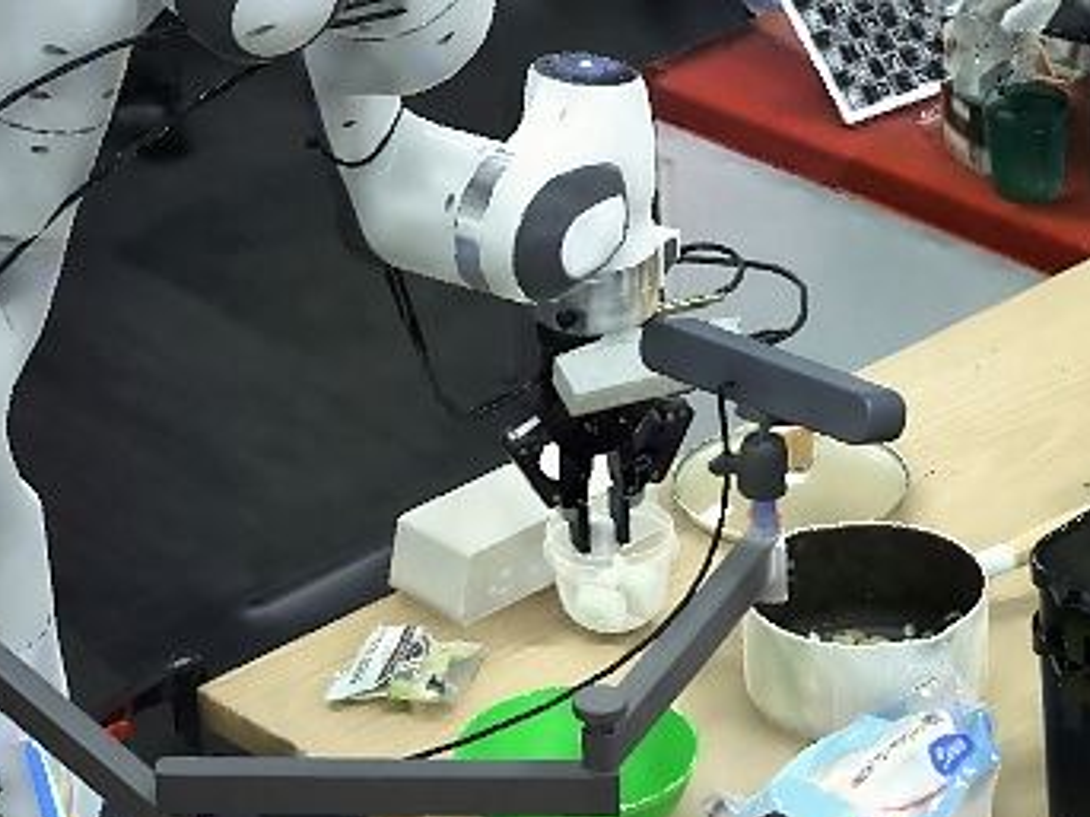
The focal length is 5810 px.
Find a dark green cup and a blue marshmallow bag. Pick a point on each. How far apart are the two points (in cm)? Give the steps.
Dark green cup: pixel (1037, 170), depth ≈ 487.9 cm
Blue marshmallow bag: pixel (875, 780), depth ≈ 365.5 cm
Difference in the image plane ≈ 50.7 cm
Depth difference = 487.9 − 365.5 = 122.4 cm
Straight-line distance = √(difference in the image plane² + depth difference²) = √(50.7² + 122.4²) = 132.5 cm
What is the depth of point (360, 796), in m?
3.122
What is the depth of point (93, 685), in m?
3.956
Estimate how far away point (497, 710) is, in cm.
374.3
